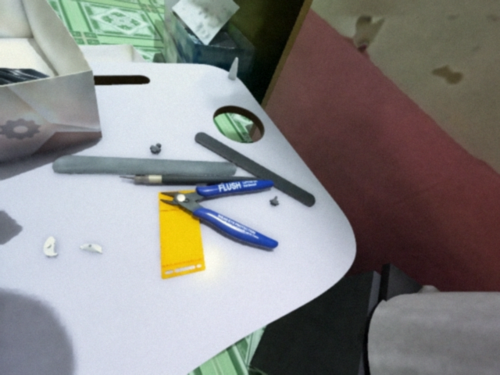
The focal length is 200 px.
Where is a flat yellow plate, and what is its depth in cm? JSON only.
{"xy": [181, 237], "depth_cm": 18.8}
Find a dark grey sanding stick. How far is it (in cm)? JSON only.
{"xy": [243, 162], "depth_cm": 26.0}
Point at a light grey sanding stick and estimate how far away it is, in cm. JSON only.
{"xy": [94, 162], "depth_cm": 19.9}
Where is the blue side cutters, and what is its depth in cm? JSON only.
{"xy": [264, 241], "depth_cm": 20.2}
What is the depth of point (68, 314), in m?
0.139
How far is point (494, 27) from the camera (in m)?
0.232
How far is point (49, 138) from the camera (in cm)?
18.2
